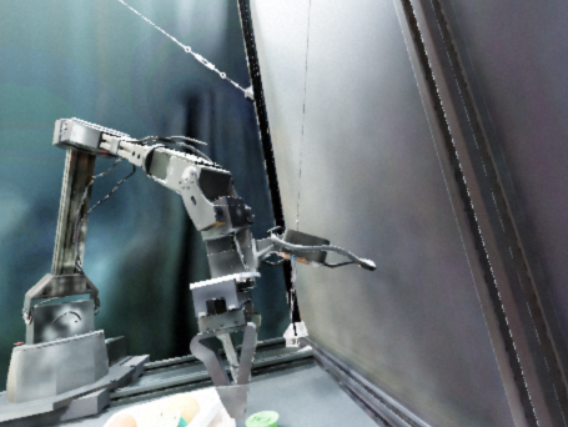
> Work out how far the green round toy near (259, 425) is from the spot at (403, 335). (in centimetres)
16.5
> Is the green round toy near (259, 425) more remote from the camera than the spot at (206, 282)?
Yes.
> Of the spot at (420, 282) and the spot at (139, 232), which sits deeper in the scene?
spot at (139, 232)
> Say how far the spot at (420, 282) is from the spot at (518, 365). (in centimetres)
9.9
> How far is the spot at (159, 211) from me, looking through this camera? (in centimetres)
76.6
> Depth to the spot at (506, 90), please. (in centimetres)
14.9
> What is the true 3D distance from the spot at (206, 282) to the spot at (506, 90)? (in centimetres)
22.6
